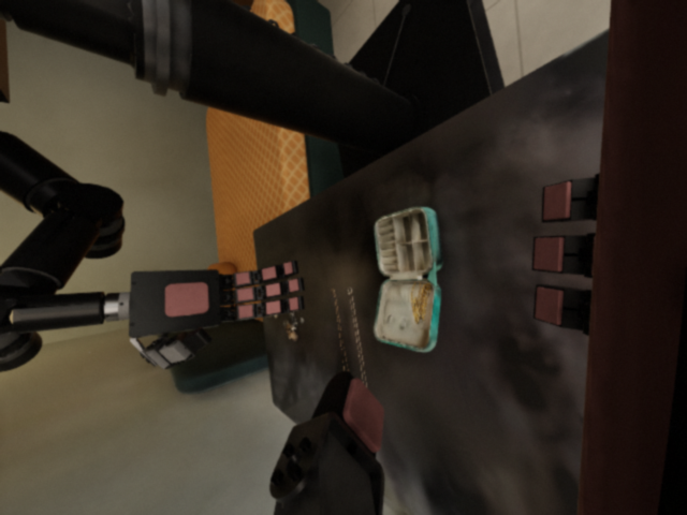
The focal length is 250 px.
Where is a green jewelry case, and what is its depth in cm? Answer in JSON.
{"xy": [404, 261], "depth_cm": 37.6}
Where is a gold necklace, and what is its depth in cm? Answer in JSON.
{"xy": [427, 285], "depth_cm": 33.7}
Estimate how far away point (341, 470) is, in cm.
8.2
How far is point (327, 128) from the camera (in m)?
0.58
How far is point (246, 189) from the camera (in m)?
1.74
